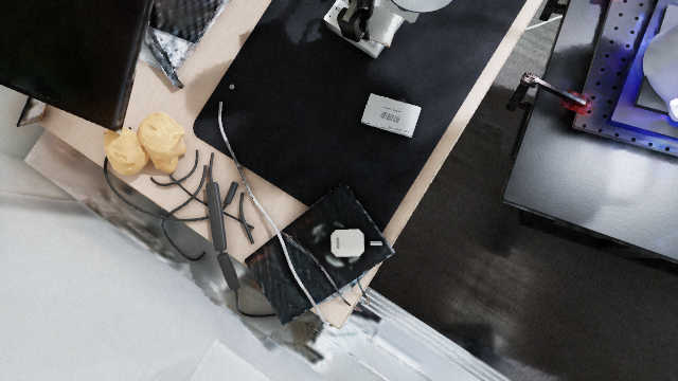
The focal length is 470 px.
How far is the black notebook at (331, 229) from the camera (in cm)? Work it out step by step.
Physical span: about 14.1 cm
Edge pixels: (312, 205), (364, 272)
Apparent span = sqrt((364 - 312)^2 + (272 - 205)^2) = 85 px
Depth = focal length * physical span / apparent span = 470 * 14.1 / 85 = 78.0 cm
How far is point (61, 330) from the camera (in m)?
0.547
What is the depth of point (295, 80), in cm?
84.1
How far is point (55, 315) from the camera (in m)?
0.568
